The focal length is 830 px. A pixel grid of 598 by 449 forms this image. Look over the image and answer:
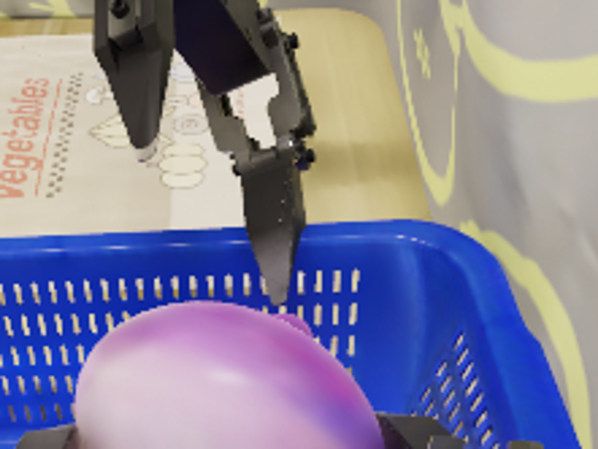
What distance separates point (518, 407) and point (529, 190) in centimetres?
10.8

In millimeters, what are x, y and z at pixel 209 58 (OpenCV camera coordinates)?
(-34, -60, 305)

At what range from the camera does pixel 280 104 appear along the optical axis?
32.2cm

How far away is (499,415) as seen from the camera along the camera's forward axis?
29.1 centimetres

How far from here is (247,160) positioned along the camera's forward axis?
32.4cm

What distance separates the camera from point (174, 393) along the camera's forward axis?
0.173 meters

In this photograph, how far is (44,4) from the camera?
67.8 centimetres

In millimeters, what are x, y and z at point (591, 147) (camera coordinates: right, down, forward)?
(103, -27, 326)

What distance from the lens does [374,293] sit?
35.5 centimetres

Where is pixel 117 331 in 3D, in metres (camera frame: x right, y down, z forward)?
(-0.044, 0.026, 0.195)

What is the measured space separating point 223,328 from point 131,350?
0.86 inches

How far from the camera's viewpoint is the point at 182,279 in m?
0.342

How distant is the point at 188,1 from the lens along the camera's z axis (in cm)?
28.3

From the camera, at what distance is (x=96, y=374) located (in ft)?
0.621
